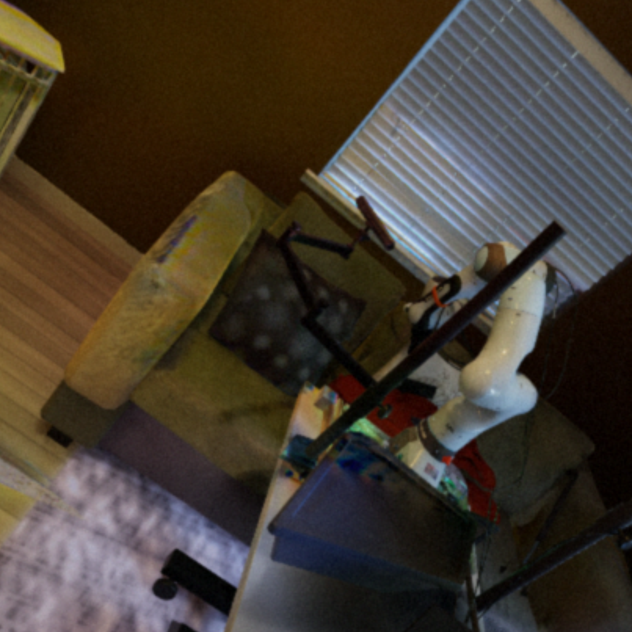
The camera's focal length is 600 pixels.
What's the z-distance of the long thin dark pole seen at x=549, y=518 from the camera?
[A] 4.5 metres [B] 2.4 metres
B

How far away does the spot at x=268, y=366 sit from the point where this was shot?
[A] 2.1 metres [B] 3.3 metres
A

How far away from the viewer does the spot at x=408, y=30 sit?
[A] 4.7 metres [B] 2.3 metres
B

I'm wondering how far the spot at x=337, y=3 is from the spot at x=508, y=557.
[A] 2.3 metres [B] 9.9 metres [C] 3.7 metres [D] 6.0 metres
A

